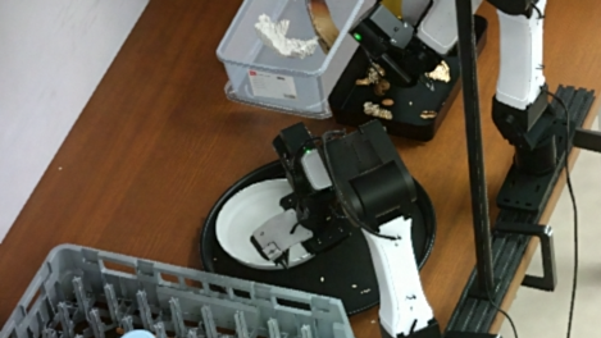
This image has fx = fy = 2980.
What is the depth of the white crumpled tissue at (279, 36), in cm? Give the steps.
True size ≈ 10.3 cm
Edge pixels: (256, 23), (312, 54)
Size in pixels = sqrt((312 - 256)^2 + (54 - 23)^2) = 64 px
Distance from the camera = focal length * true size / size in pixels = 2980 * 10.3 / 64 = 479.6 cm
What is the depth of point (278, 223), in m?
4.388
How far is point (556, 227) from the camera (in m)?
5.567
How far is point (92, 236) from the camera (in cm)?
461.7
